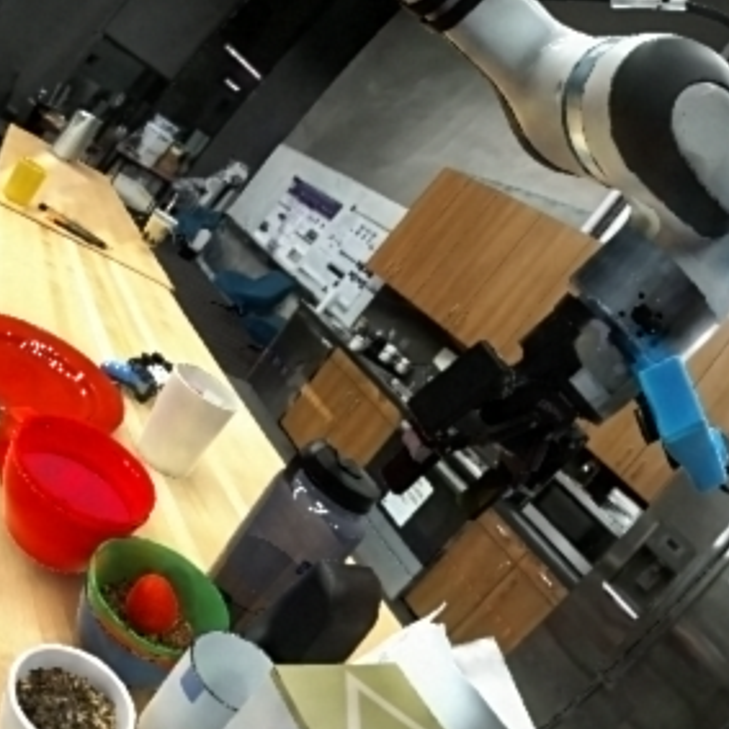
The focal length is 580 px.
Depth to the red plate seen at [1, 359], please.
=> 0.635 m
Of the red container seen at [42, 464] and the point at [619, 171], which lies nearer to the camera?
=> the point at [619, 171]
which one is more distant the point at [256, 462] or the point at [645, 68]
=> the point at [256, 462]
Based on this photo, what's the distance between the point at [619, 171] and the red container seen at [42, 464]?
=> 0.498 m
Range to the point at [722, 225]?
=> 0.262 m
